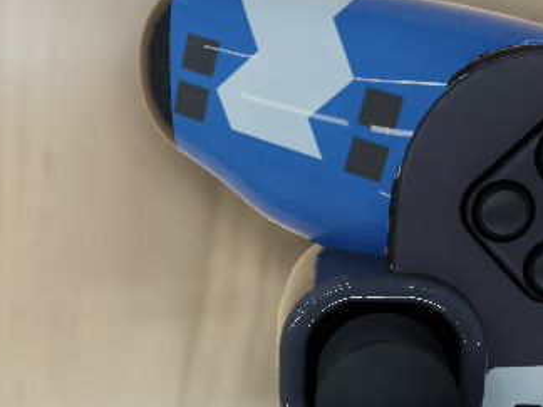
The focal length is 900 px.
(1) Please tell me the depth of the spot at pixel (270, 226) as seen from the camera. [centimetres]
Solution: I'd estimate 16.7 centimetres.
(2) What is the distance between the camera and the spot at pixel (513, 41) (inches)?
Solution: I'd estimate 4.9 inches.
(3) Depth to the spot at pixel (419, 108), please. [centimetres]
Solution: Depth: 12.2 centimetres.
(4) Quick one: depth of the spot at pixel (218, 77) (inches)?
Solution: Somewhere near 5.3 inches.
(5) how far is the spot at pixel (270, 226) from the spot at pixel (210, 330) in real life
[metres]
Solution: Approximately 0.024 metres.
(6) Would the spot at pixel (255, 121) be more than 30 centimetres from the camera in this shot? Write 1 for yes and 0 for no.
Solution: 0
